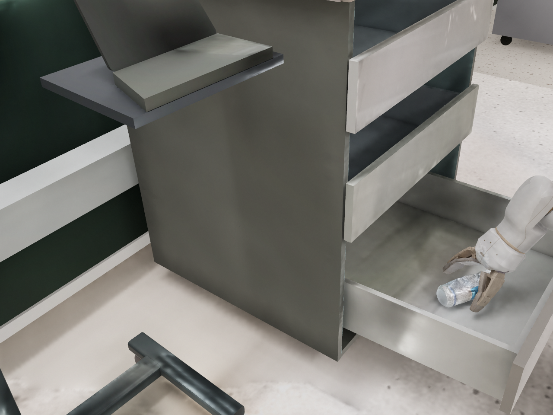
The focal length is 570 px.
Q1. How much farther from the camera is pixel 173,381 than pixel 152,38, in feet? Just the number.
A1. 1.4

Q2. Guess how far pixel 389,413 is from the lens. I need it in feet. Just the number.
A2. 4.0

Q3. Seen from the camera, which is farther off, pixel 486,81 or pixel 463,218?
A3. pixel 486,81

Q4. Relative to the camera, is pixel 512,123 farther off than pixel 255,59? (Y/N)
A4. Y

